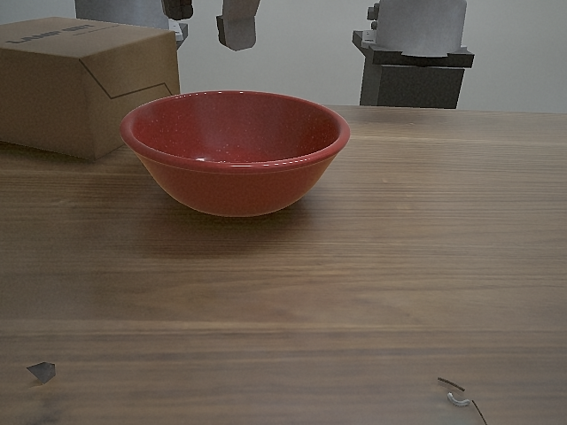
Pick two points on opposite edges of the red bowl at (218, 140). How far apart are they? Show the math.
Real span: about 12.6 cm
Opposite edges: (135, 153), (337, 153)
Apparent span = 337 - 135 = 202 px
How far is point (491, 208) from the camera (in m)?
0.371
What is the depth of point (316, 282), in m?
0.281
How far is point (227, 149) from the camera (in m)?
0.420
